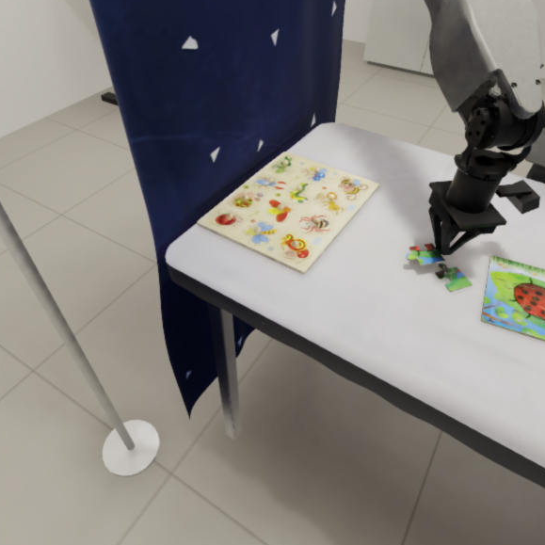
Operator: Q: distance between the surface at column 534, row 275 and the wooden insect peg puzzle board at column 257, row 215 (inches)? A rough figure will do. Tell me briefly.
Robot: They're about 18 inches apart.
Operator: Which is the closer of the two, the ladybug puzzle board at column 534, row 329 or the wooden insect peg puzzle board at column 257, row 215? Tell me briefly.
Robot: Should be the ladybug puzzle board.
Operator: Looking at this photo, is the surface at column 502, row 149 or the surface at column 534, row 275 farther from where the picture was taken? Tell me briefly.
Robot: I'd go with the surface at column 534, row 275.
